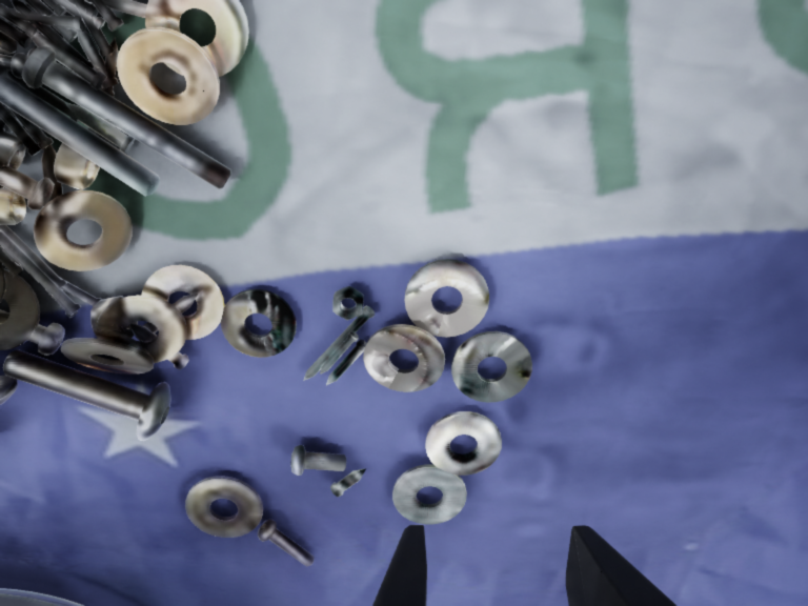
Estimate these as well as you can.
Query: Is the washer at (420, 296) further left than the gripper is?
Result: Yes
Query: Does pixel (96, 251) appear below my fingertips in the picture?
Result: No.
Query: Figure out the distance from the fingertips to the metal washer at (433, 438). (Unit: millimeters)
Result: My estimate: 30 millimeters.
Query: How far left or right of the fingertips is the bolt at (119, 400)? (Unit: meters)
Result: 0.073 meters to the left to line up with the bolt at (119, 400).
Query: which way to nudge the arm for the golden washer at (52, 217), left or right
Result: Left, I think.
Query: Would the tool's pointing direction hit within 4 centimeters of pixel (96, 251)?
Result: No
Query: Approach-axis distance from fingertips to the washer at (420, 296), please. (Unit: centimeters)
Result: About 2.7 centimeters along the axis.
